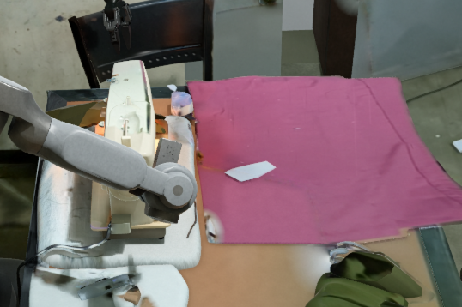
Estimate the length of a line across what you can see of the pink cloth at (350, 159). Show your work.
Actual size ≈ 58.8 cm
Edge pixels: (196, 161), (436, 159)
Size in pixels = √((436 − 196)² + (161 − 159)²) = 240 px
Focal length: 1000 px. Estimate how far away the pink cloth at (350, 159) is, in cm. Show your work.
Depth = focal length × actual size / size in pixels = 1000 × 58.8 / 240 = 245.0 cm
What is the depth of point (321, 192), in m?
2.38
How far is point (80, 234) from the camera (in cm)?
224.9
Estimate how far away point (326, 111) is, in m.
2.63
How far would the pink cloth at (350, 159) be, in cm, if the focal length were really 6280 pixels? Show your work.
Depth = focal length × actual size / size in pixels = 6280 × 58.8 / 240 = 1538.6 cm
